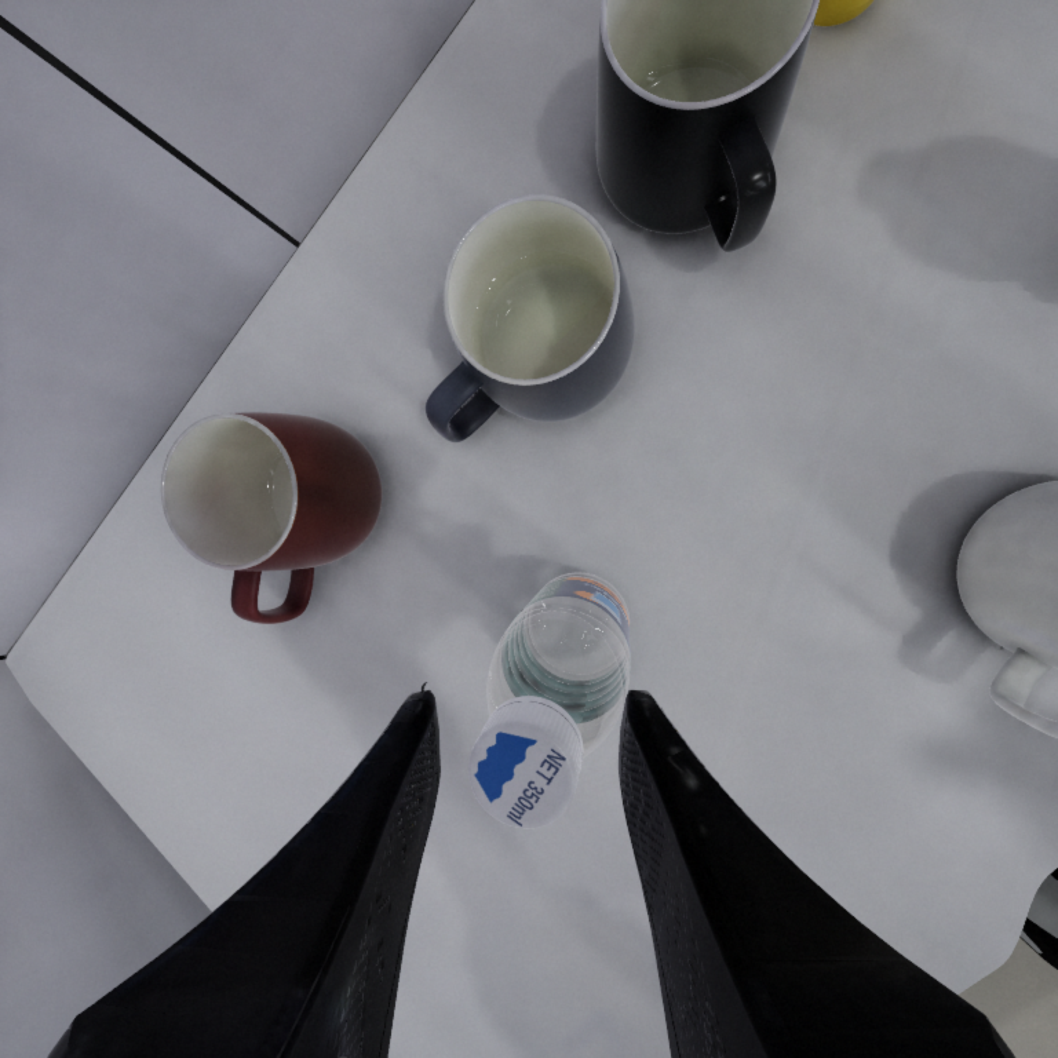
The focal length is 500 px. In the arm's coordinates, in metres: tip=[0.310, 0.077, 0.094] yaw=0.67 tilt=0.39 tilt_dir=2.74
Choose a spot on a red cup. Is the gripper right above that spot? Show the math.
Red cup: pixel (261, 470)
Where the gripper would land: (568, 634)
Offset right in the image ≈ -0.214 m
Offset up in the image ≈ 0.068 m
Image right, in the arm's axes = (cos(yaw), sin(yaw)) = (cos(0.67), sin(0.67)) = (0.784, 0.621)
Image up, in the arm's axes = (-sin(yaw), cos(yaw)) = (-0.621, 0.784)
Move = offset right * image right + offset up * image up = -0.214 * (0.784, 0.621) + 0.068 * (-0.621, 0.784) = (-0.210, -0.080) m
Goal = tip + move = (0.310, 0.077) + (-0.210, -0.080) = (0.100, -0.003) m
Length of the move = sqrt((-0.210)^2 + (-0.080)^2) = 0.225 m
Lined up (within 0.02 m)? 0.225 >= 0.02, so no
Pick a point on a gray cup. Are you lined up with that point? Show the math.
Gray cup: pixel (554, 347)
Where the gripper would land: (568, 634)
Offset right in the image ≈ -0.019 m
Offset up in the image ≈ 0.131 m
Image right, in the arm's axes = (cos(yaw), sin(yaw)) = (cos(0.67), sin(0.67)) = (0.784, 0.621)
Image up, in the arm's axes = (-sin(yaw), cos(yaw)) = (-0.621, 0.784)
Move = offset right * image right + offset up * image up = -0.019 * (0.784, 0.621) + 0.131 * (-0.621, 0.784) = (-0.096, 0.091) m
Goal = tip + move = (0.310, 0.077) + (-0.096, 0.091) = (0.214, 0.168) m
Length of the move = sqrt((-0.096)^2 + 0.091^2) = 0.132 m
Lined up (within 0.02 m)? 0.132 >= 0.02, so no
